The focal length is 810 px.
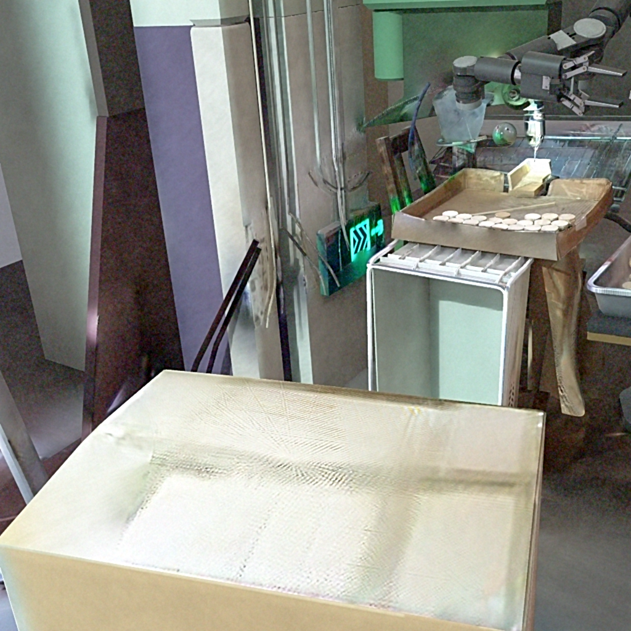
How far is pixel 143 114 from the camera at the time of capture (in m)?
2.095

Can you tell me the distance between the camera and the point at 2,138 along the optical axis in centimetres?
250.3

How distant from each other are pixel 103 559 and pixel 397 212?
113.6 cm

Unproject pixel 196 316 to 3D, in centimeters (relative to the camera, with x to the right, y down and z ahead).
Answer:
(-33.9, 0.3, 228.9)

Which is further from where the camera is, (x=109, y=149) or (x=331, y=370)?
(x=331, y=370)

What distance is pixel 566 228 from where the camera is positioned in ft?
5.583

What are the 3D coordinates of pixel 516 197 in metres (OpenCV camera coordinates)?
(0.515, -0.302, 2.062)

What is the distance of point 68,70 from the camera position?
87.24 inches

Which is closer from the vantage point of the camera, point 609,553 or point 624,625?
point 624,625

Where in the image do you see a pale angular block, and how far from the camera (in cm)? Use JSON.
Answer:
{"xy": [519, 183], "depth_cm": 210.7}

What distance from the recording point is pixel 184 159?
2.084m

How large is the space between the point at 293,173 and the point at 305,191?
6.7 cm

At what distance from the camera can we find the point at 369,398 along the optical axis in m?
1.202

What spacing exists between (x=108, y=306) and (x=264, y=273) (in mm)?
424

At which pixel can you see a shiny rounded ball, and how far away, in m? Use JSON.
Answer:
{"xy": [505, 135], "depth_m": 1.942}

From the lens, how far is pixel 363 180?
2.354 m

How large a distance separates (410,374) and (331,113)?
719 mm

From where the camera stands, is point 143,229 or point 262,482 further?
point 143,229

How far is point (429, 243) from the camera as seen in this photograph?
183.1cm
